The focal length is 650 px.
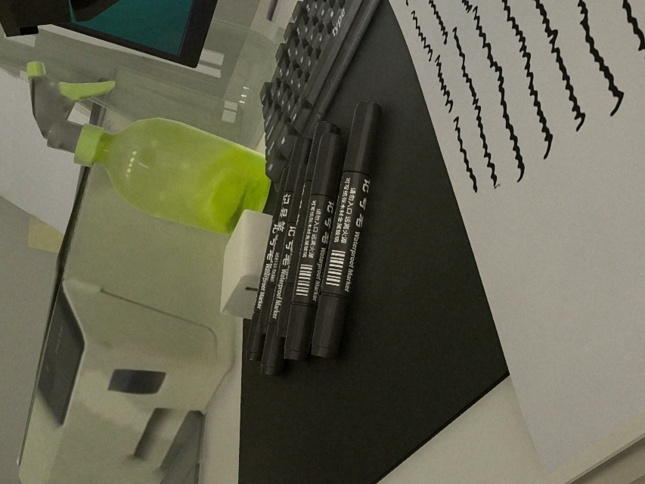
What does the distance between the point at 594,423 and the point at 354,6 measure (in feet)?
0.998

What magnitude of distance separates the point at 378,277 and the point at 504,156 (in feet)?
0.323

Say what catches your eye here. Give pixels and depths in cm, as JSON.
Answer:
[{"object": "green spray bottle", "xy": [168, 172], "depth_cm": 51.4}, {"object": "black marker", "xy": [361, 138], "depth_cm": 34.2}]

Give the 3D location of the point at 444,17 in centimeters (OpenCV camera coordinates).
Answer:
(5.8, -10.6, 30.5)

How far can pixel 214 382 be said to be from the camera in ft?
1.763

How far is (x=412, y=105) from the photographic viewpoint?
1.046 ft

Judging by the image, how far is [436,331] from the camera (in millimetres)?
251

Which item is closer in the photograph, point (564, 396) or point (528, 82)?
point (564, 396)

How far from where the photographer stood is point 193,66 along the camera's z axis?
0.555 meters

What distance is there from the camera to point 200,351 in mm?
521

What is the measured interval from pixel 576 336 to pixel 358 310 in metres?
0.152

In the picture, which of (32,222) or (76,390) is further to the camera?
(32,222)

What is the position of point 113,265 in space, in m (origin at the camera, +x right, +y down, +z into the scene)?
(-0.173, 0.019, 0.538)

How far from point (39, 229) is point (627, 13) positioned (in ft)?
3.506

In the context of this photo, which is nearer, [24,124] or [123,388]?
[123,388]

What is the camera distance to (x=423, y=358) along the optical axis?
25.6cm

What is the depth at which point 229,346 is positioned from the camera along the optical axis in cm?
53.4

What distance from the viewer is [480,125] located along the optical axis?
0.254 meters
